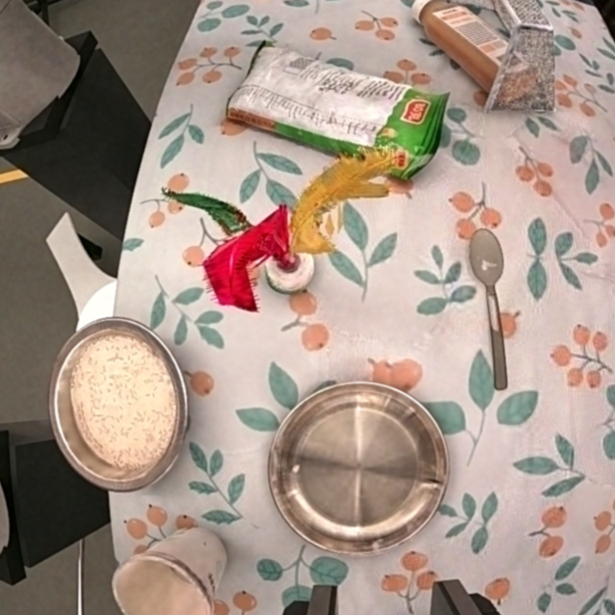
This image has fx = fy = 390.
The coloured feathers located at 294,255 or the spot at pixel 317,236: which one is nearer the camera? The closer one is the spot at pixel 317,236.
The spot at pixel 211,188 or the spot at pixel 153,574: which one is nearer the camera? The closer one is the spot at pixel 153,574.
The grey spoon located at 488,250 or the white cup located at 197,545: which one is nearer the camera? The closer one is the white cup.
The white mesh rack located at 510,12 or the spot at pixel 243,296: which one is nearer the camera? The closer one is the spot at pixel 243,296.
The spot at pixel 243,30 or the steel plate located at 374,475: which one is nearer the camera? The closer one is the steel plate located at 374,475.
